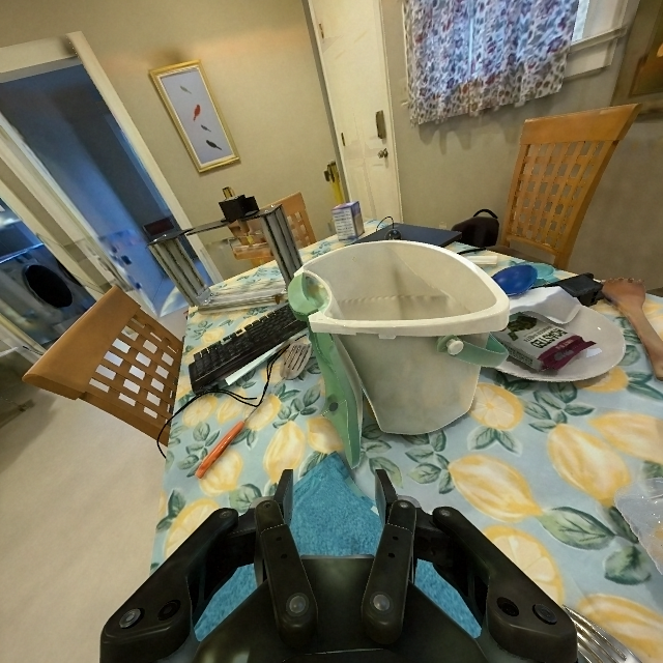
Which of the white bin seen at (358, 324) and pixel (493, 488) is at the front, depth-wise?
the white bin seen at (358, 324)
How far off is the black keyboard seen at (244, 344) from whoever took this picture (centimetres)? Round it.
64 centimetres
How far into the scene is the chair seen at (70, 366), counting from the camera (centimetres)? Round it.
55 centimetres
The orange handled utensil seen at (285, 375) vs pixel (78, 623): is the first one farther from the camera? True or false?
false
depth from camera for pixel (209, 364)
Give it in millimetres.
618 millimetres
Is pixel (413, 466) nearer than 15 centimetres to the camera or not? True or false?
false
